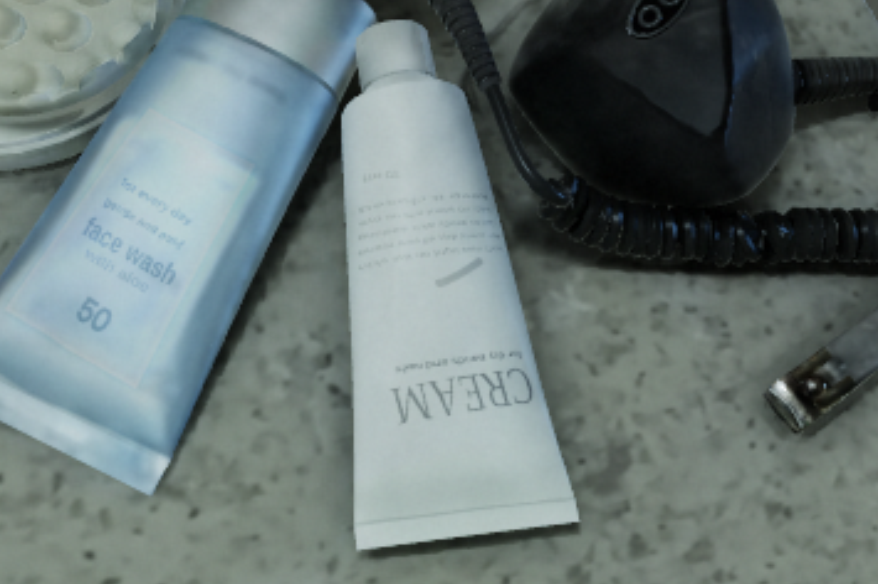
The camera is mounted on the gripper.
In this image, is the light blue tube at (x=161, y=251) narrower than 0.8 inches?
no

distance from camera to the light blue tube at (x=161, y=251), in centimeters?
about 23.8 centimeters

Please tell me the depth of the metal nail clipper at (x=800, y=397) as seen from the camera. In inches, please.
about 9.4 inches

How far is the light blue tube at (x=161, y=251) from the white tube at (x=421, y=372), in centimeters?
about 6.1 centimeters

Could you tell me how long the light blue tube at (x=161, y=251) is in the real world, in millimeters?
about 96 millimeters

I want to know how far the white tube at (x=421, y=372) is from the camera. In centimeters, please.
about 22.9 centimeters

